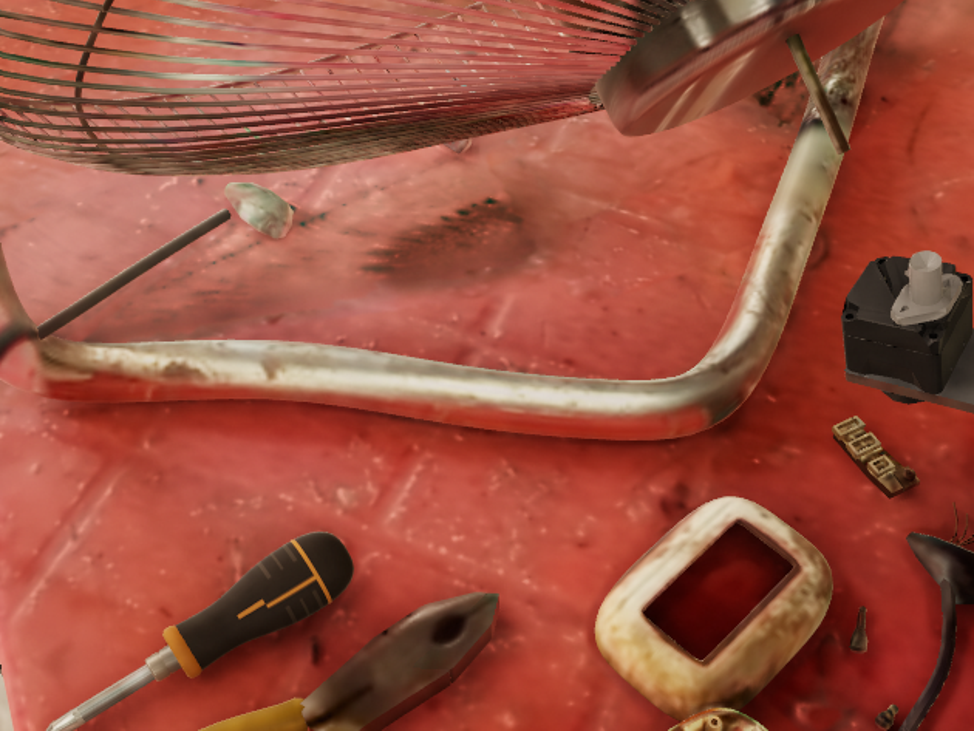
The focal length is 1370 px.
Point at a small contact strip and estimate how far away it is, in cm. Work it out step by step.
Location: (888, 482)
Edge pixels: (837, 423), (907, 490)
Apparent span = sqrt((907 - 837)**2 + (490 - 423)**2) = 97 px
Real span ~ 3.8 cm
Depth = focal length * real span / apparent span = 1370 * 3.8 / 97 = 53.7 cm
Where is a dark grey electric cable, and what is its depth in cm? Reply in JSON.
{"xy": [963, 588], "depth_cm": 49.2}
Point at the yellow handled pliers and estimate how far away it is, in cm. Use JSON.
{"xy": [436, 657], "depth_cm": 46.3}
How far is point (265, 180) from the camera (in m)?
0.618
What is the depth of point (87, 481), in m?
0.513
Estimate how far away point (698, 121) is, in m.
0.656
